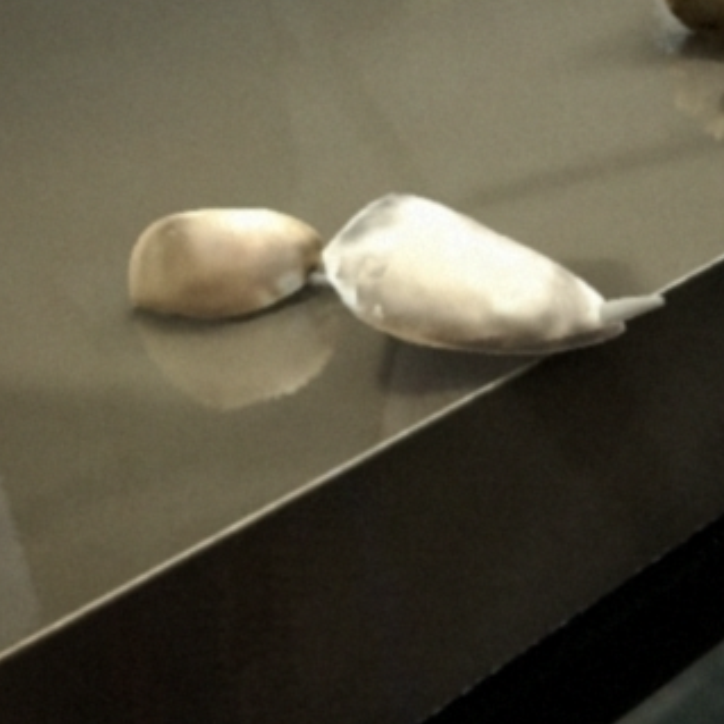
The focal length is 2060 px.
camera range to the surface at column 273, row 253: 31.4 centimetres
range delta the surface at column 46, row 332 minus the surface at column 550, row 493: 4.5 centimetres
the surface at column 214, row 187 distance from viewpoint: 39.7 centimetres
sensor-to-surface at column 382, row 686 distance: 26.3 centimetres
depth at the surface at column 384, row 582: 26.1 centimetres
